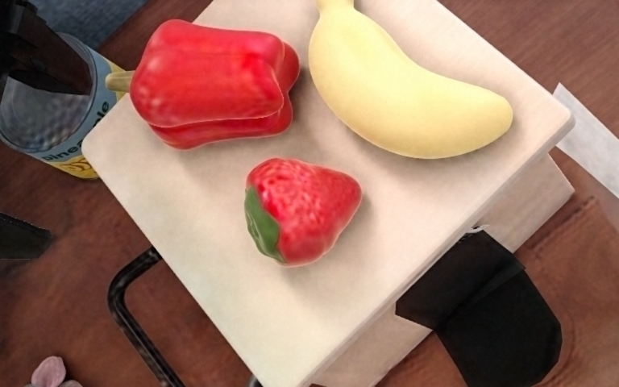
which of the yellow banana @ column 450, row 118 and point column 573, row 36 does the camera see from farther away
point column 573, row 36
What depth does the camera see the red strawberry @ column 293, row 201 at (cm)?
about 38.4 centimetres
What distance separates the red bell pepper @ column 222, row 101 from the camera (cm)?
about 40.9 centimetres
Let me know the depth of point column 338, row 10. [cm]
about 41.7 centimetres
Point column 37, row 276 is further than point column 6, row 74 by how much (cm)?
about 21.4 centimetres
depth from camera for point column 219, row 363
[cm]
about 53.6 centimetres
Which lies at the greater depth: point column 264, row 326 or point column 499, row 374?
point column 499, row 374
